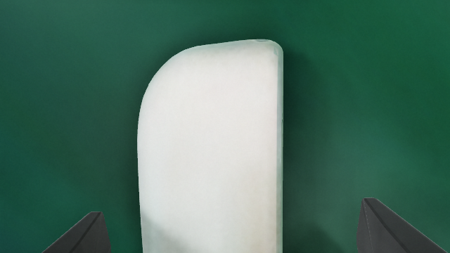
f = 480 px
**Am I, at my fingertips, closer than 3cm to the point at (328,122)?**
Nope

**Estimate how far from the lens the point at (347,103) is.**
14.1cm

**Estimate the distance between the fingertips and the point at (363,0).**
7.2cm

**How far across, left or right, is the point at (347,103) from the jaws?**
Right 3.4cm

